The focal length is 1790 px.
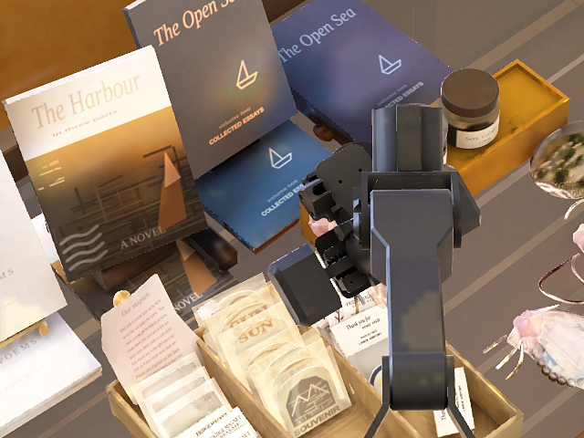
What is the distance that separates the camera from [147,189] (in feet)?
5.559

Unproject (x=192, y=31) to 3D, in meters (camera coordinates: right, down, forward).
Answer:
(-0.098, -0.184, 1.757)

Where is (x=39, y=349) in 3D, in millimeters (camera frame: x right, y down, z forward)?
(-242, 125, 1710)

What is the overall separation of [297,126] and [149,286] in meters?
0.325

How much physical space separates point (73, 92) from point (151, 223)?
0.534ft

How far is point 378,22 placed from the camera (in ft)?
6.427

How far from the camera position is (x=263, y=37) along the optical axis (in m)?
1.810

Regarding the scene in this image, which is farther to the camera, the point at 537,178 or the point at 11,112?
the point at 537,178

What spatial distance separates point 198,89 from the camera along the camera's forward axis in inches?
70.21

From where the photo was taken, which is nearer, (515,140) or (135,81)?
(135,81)

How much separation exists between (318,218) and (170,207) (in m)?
0.260

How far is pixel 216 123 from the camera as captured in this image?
1810 mm

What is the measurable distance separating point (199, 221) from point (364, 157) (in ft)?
0.916

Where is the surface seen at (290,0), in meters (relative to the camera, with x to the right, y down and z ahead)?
(-0.002, -0.248, 2.029)

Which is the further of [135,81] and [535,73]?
[535,73]

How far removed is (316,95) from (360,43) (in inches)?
3.54

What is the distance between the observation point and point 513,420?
1.608 metres

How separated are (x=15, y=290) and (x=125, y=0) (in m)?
0.346

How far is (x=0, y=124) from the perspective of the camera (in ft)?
5.965

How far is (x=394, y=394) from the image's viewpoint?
119.5cm

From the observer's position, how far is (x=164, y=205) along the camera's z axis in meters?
1.709
